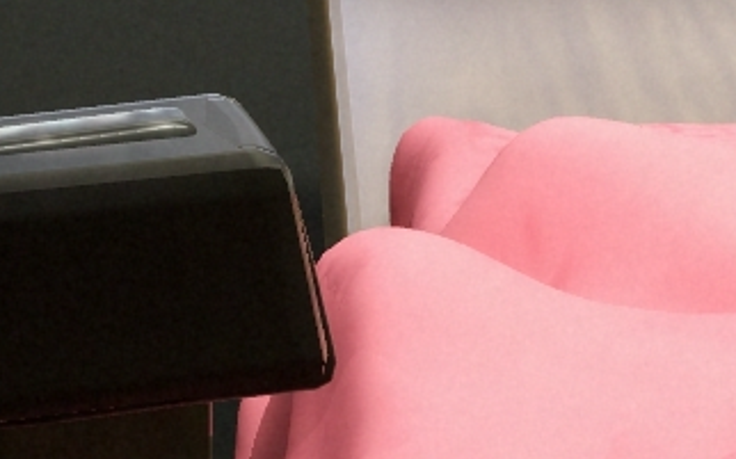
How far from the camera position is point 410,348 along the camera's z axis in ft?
1.396

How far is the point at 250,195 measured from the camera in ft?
1.105

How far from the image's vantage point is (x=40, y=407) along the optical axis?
13.45 inches

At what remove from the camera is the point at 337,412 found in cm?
43.3

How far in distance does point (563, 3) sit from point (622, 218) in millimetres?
174

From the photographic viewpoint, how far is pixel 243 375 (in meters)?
0.343

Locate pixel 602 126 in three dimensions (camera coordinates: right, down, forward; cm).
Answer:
(2.7, -1.2, 51.1)

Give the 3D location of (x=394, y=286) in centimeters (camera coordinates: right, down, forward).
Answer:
(0.3, 0.5, 43.1)

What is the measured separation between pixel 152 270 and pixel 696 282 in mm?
170

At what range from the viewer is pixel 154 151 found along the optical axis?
339 mm

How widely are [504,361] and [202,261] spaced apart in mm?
90

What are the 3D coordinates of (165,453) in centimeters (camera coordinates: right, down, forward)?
(-1.6, 1.7, 35.1)

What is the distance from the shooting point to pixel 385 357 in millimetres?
426

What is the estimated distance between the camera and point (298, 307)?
0.342 m

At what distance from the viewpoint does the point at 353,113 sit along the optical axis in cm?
62.9
